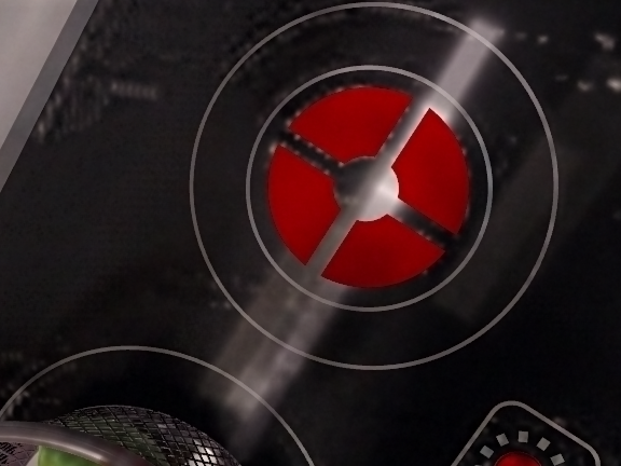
camera depth of point (157, 238) (cm) ... 18.8
closest to lens, point (18, 93) or the wire mesh basket near (56, 434) ... wire mesh basket near (56, 434)
point (58, 203) depth from viewpoint (cm) ... 19.2
point (519, 159) distance from lens (cm) ... 17.1
